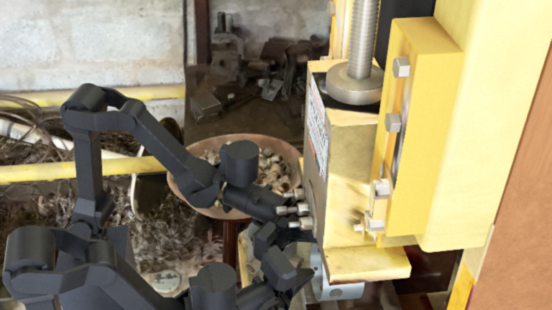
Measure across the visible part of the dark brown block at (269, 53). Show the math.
True size ≈ 8.9 cm
Opposite edges: (260, 52), (283, 57)
Apparent size = √((283 − 260)² + (57 − 52)²) = 24 px
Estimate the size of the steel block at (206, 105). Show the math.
True size ≈ 10.3 cm
Opposite edges: (192, 112), (219, 101)
Apparent size = √((219 − 192)² + (112 − 101)²) = 29 px
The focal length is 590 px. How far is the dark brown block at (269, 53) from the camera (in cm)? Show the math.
Depth = focal length × true size ÷ apparent size = 590 × 8.9 ÷ 24 = 218.8 cm
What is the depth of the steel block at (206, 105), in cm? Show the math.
Depth = focal length × true size ÷ apparent size = 590 × 10.3 ÷ 29 = 209.6 cm
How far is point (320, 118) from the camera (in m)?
0.82
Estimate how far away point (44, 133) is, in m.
2.15
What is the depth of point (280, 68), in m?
2.27
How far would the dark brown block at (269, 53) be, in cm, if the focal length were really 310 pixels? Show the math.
Depth = focal length × true size ÷ apparent size = 310 × 8.9 ÷ 24 = 115.0 cm
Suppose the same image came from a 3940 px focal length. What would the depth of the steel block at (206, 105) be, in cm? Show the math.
Depth = focal length × true size ÷ apparent size = 3940 × 10.3 ÷ 29 = 1399.4 cm
